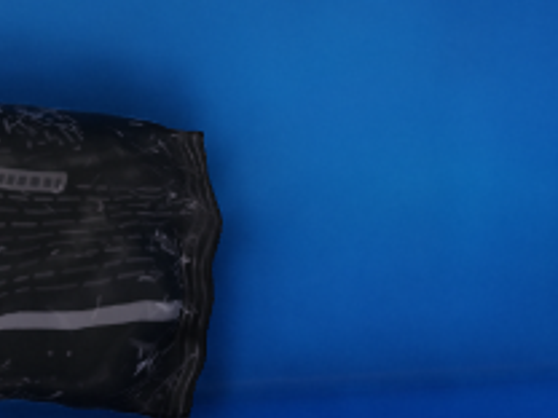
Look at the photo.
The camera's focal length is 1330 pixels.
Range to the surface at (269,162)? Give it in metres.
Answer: 0.311 m
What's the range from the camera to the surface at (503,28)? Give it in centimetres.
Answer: 30.7 cm
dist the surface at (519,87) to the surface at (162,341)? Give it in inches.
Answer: 4.0 in
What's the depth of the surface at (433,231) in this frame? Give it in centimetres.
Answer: 31.5 cm
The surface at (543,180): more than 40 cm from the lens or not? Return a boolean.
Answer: false
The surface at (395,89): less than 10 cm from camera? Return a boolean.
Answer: false
